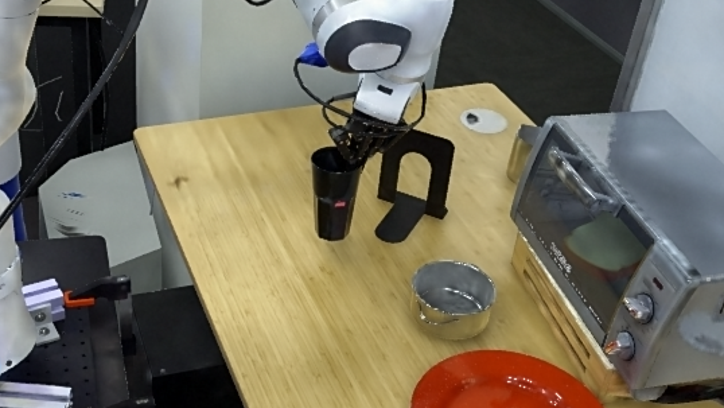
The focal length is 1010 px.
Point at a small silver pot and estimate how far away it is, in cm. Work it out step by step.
Position in the image: (442, 292)
Opposite edges: (412, 297), (493, 302)
Span in pixels = √((493 − 412)² + (302 − 297)²) = 81 px
Real span ≈ 12.2 cm
Distance = focal length × real span / span in pixels = 1010 × 12.2 / 81 = 152.1 cm
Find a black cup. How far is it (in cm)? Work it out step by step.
Position in the image: (331, 210)
Opposite edges: (313, 193), (356, 193)
Span in pixels = 356 − 313 = 43 px
Real span ≈ 6.3 cm
Distance = focal length × real span / span in pixels = 1010 × 6.3 / 43 = 148.0 cm
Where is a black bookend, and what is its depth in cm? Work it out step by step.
Position in the image: (431, 148)
Opposite edges: (408, 235), (420, 130)
Span in pixels = √((420 − 408)² + (235 − 130)²) = 106 px
Real span ≈ 17.1 cm
Distance = focal length × real span / span in pixels = 1010 × 17.1 / 106 = 162.9 cm
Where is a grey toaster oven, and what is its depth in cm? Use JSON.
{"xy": [653, 259], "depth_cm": 123.5}
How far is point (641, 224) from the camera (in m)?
1.271
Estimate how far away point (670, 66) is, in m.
1.862
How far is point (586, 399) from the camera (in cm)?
131.9
